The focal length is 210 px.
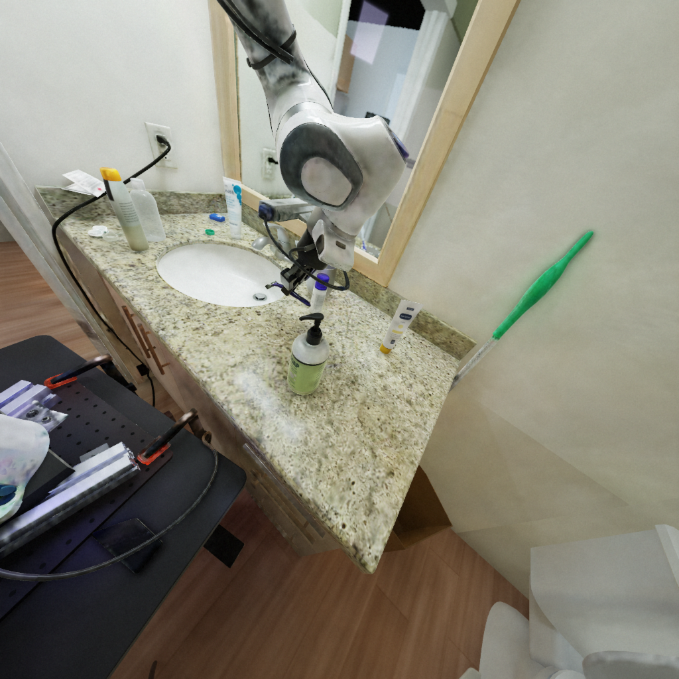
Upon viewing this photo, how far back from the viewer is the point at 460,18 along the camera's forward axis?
39.2 centimetres

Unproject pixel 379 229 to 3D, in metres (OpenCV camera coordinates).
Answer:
(0.120, -0.331, 0.640)

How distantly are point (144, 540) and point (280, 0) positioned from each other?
0.70 metres

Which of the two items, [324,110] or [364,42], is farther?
[364,42]

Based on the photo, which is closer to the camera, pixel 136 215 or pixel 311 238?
pixel 311 238

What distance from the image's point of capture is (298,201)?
0.41 metres

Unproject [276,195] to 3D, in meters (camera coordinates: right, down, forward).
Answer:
(-0.239, -0.549, 0.816)

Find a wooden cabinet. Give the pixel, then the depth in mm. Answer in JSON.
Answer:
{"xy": [289, 530], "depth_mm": 711}

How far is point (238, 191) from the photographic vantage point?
29.13 inches

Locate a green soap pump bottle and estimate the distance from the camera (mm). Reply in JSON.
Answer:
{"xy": [305, 370], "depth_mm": 373}

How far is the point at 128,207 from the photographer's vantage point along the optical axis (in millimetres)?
561

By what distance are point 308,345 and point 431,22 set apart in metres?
0.67

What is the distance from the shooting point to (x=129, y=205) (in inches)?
22.09

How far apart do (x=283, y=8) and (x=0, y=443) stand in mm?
602

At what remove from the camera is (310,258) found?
41.7 cm

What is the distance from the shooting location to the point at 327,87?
563 mm

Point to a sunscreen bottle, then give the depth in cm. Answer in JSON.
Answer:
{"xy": [114, 193], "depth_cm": 53.0}

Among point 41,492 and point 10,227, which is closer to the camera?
point 41,492

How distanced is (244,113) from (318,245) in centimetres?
79.3

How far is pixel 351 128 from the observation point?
0.859ft
